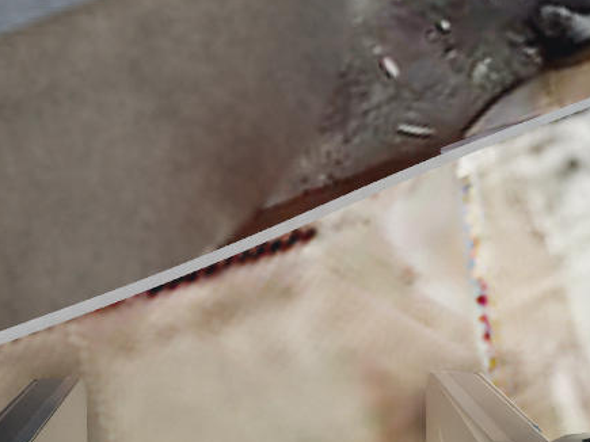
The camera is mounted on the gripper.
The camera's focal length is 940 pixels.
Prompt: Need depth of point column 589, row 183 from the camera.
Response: approx. 12.7 centimetres

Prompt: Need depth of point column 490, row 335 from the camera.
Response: approx. 12.7 centimetres

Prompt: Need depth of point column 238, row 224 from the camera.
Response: approx. 95.2 centimetres

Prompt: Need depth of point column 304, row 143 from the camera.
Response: approx. 95.2 centimetres

